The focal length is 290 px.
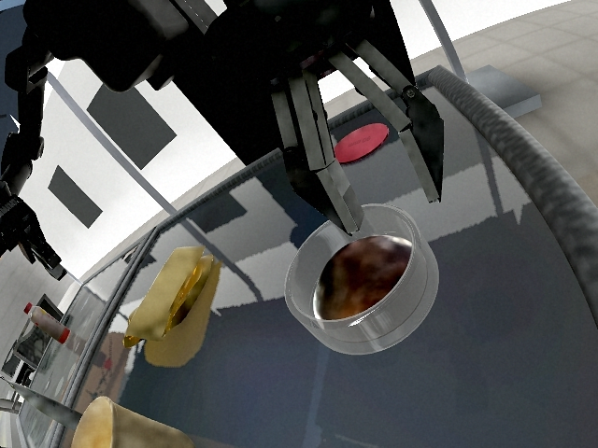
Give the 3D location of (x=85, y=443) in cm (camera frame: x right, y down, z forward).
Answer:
(-18.6, 19.1, 14.7)

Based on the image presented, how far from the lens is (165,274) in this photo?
37.6cm

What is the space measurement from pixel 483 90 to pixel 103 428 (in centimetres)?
206.8

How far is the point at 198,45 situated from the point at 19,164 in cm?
59.6

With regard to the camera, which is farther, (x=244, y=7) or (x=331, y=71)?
(x=331, y=71)

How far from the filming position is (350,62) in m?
0.12

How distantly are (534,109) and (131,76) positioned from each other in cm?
179.0

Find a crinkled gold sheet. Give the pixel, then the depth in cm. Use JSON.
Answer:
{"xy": [165, 299], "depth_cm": 33.2}

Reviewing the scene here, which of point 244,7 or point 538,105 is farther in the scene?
point 538,105

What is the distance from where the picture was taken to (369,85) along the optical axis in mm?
119

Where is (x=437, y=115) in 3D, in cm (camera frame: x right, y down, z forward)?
(6.3, -5.0, 11.4)

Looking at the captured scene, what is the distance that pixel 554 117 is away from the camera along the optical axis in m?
0.99

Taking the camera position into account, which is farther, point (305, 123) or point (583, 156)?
point (583, 156)

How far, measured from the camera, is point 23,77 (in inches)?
15.01

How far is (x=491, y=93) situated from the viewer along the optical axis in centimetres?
132.4

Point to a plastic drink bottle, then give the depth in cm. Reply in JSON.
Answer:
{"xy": [43, 321], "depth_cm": 63.3}

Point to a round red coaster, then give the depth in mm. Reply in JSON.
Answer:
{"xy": [363, 142], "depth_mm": 377}

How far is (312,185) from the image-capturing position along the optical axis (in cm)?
14.8

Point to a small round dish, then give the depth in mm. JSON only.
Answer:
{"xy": [374, 295], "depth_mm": 183}

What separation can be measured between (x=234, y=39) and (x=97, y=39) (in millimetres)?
490

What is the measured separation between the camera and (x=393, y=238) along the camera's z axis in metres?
0.21
